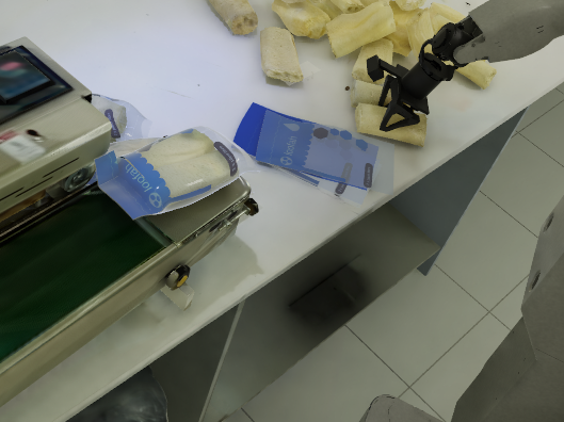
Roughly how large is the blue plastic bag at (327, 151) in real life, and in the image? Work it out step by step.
Real span ≈ 26.0 cm
Edge pixels: (260, 134), (394, 168)
Span in pixels = √((394 - 260)² + (168 - 134)²) = 138 px
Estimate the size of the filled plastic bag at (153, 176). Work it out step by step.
Real span ≈ 20.6 cm
Edge pixels: (103, 191), (244, 151)
Span in pixels = √((244 - 103)² + (191 - 151)²) = 147 px
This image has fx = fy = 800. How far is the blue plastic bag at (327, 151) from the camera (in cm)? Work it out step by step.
Distance = focal length × real span / span in pixels = 800 × 26.0 / 138 = 150.7 cm
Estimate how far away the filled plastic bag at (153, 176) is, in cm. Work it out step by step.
Distance = focal length × real span / span in pixels = 800 × 20.6 / 147 = 112.1 cm
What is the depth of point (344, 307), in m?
2.105
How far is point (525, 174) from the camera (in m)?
2.887
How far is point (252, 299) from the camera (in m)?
2.053
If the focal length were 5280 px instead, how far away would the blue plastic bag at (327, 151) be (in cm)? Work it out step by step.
Distance = focal length × real span / span in pixels = 5280 × 26.0 / 138 = 994.8 cm
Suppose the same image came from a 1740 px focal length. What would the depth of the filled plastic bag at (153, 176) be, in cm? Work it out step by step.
Distance = focal length × real span / span in pixels = 1740 × 20.6 / 147 = 243.8 cm
